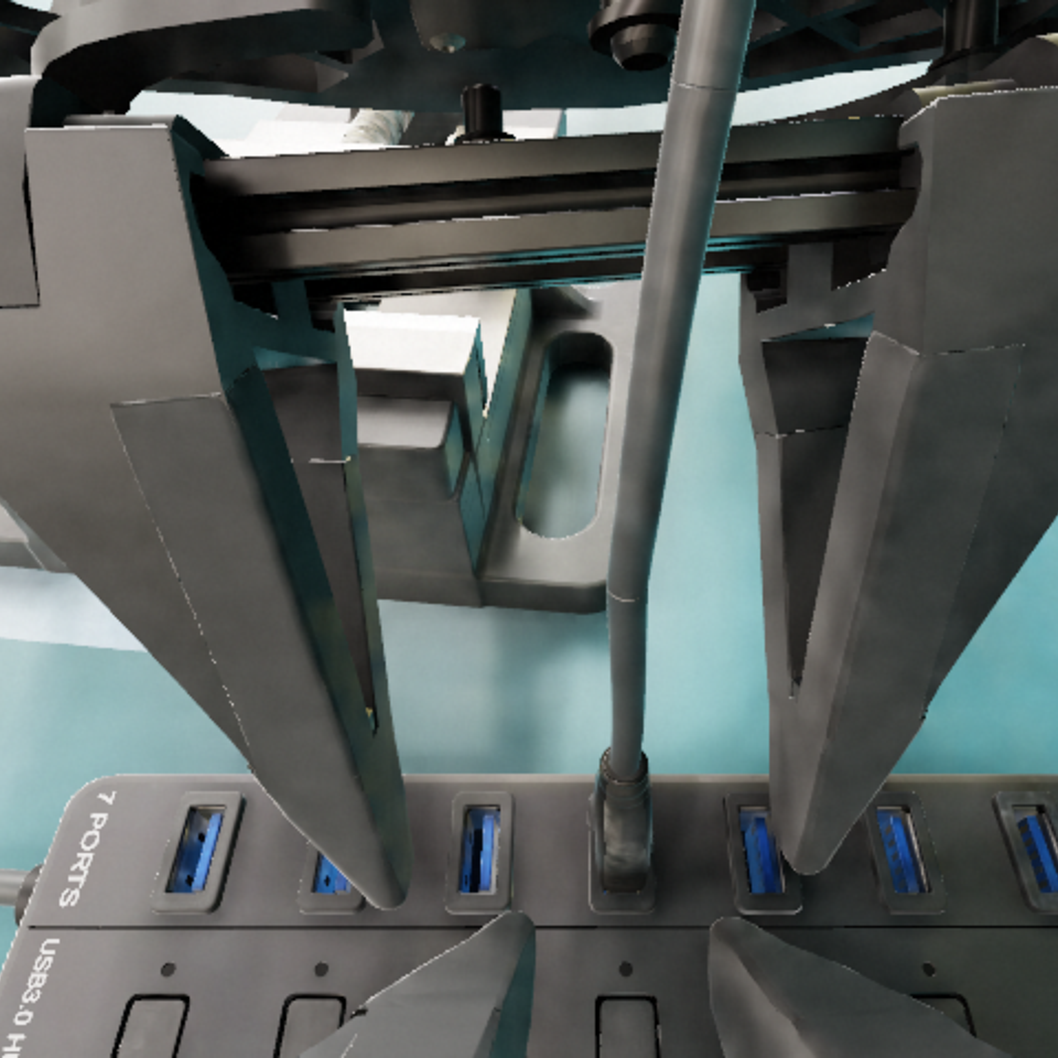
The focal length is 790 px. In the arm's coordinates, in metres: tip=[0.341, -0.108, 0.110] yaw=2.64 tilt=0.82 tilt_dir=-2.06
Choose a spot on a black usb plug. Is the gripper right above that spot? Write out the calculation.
Black usb plug: pixel (624, 816)
Spot straight below the gripper: (615, 980)
Offset right in the picture ≈ 0.001 m
Offset up in the picture ≈ 0.015 m
Picture right, in the arm's axes = (cos(yaw), sin(yaw)) = (cos(2.64), sin(2.64)) = (-0.877, 0.481)
Picture up, in the arm's axes = (-sin(yaw), cos(yaw)) = (-0.481, -0.877)
Move = offset right × picture right + offset up × picture up = 0.001 × (-0.877, 0.481) + 0.015 × (-0.481, -0.877) = (-0.008, -0.013) m
Target = tip + move = (0.341, -0.108) + (-0.008, -0.013) = (0.333, -0.121) m
Distance to move = √((-0.008)² + (-0.013)²) = 0.015 m
Lined up (within 0.02 m)? 0.015 < 0.02, so yes
